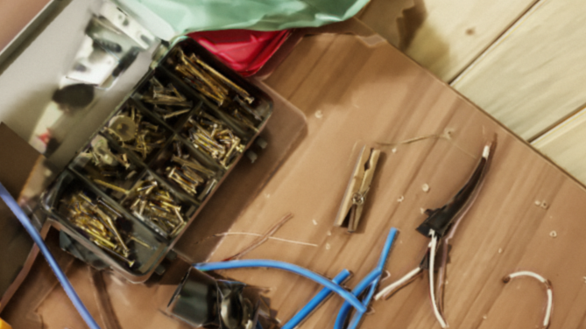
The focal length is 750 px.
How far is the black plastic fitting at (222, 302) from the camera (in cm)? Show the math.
Real span ≈ 4.2 cm
Edges: (201, 326), (242, 282)
Span in the image = √((242 − 201)² + (326 − 282)²) = 60 px
Depth = focal length × real span / span in the image = 750 × 4.2 / 60 = 52.5 cm
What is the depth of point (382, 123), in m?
0.625
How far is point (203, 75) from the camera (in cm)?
56.4
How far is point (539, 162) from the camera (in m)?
0.654
